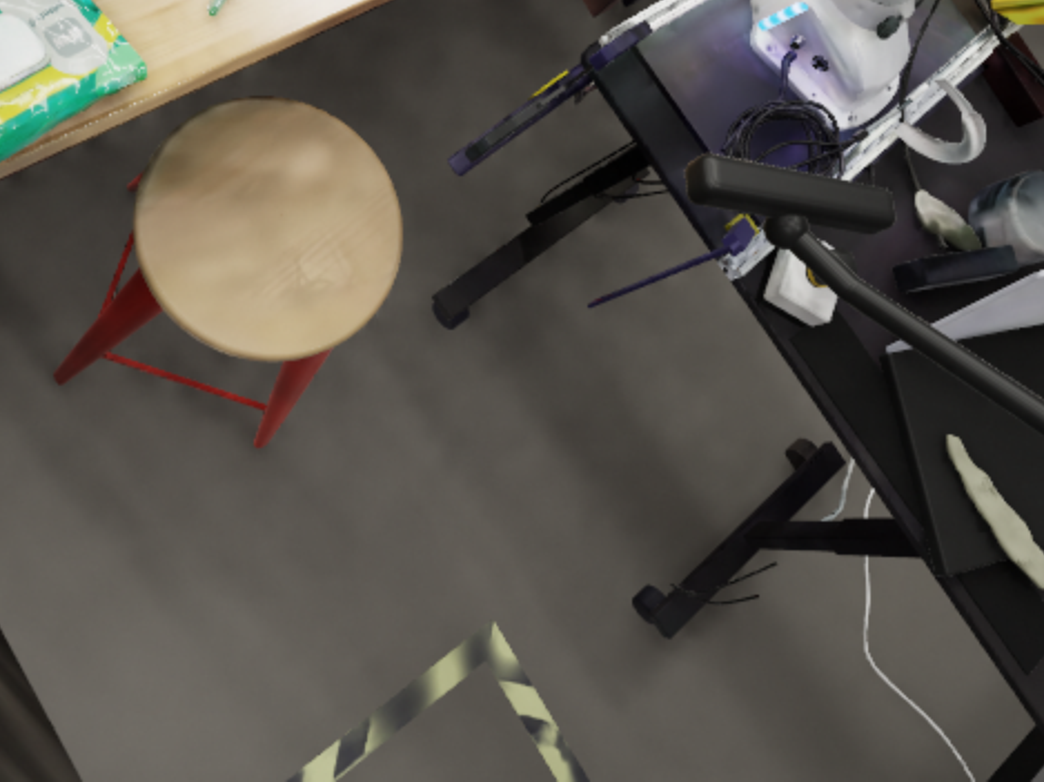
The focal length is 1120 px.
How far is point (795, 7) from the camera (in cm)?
127.5
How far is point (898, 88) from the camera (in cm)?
140.0
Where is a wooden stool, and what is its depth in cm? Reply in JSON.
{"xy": [230, 214], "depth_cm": 134.5}
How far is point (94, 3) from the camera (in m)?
0.990
